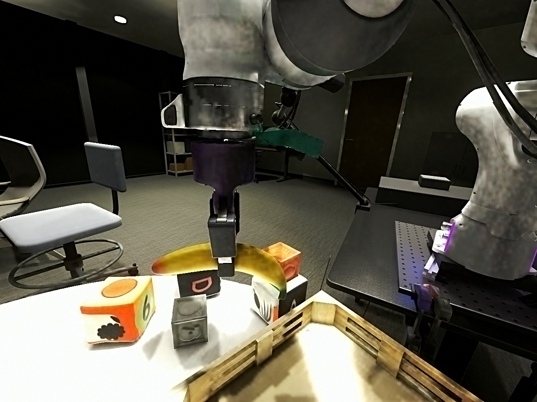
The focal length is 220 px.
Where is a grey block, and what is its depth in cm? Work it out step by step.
Pixel: (196, 312)
Edge pixels: (171, 322), (207, 320)
Size in pixels = √((207 - 171)² + (322 - 320)²) = 36 px
Actual size ≈ 5.5 cm
Depth = focal length × actual size / size in pixels = 220 × 5.5 / 36 = 33.6 cm
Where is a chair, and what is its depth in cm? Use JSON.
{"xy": [51, 226], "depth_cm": 111.9}
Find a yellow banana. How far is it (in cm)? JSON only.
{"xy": [263, 263], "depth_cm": 29.3}
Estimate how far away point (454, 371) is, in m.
0.53
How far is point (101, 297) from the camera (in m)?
0.35
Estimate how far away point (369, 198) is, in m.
1.21
